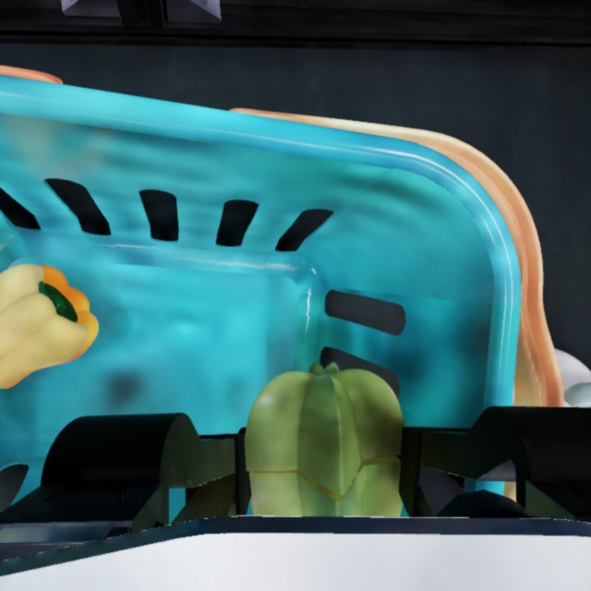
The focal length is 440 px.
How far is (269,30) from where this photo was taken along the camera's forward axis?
231 millimetres

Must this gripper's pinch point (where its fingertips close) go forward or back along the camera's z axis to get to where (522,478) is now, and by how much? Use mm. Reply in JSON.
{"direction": "back", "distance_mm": 74}

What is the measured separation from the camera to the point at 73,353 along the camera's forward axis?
202 mm

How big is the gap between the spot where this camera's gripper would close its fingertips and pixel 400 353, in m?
0.063

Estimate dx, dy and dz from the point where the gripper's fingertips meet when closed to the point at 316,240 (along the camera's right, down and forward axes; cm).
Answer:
(0.2, -8.0, 8.4)

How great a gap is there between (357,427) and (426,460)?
0.072ft

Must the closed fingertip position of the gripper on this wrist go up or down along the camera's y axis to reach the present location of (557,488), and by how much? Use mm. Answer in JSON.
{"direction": "up", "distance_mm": 22}

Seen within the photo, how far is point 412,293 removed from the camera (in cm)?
18.4

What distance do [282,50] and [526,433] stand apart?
246mm

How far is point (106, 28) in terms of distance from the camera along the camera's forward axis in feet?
0.706

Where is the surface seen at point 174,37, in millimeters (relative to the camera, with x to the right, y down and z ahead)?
(-64, -138, 235)

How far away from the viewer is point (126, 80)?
9.20 inches

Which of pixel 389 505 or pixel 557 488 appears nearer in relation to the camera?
pixel 557 488

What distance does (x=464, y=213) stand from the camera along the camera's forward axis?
0.141 meters

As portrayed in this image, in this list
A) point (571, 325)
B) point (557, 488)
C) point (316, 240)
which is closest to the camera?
point (557, 488)

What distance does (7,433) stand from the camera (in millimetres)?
228

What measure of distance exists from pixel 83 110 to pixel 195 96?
0.146 metres

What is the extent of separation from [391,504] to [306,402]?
42 millimetres

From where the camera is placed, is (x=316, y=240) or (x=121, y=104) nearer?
(x=121, y=104)

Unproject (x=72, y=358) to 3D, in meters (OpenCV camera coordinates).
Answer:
(-0.107, 0.030, 0.210)

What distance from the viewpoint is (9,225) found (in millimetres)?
212

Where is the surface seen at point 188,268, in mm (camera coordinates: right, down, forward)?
(-59, -15, 244)

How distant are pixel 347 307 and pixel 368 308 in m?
0.014

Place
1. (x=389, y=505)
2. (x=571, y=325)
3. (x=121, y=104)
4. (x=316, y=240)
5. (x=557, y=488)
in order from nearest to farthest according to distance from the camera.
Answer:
(x=557, y=488) → (x=121, y=104) → (x=389, y=505) → (x=316, y=240) → (x=571, y=325)

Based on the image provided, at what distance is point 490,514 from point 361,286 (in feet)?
0.616

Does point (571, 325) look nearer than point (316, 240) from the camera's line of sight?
No

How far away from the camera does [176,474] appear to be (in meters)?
0.080
